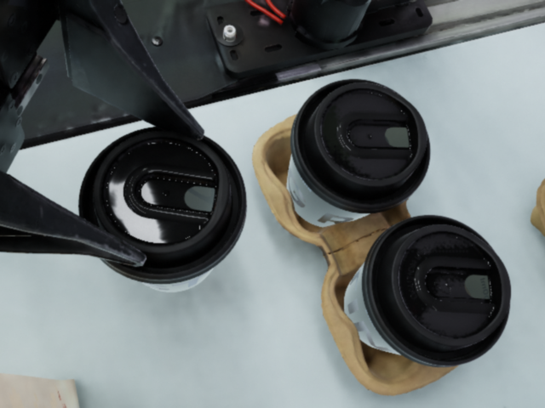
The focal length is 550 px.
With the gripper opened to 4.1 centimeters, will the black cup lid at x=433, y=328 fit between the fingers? nope
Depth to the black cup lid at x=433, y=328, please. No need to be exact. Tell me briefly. 30 centimeters, roughly.
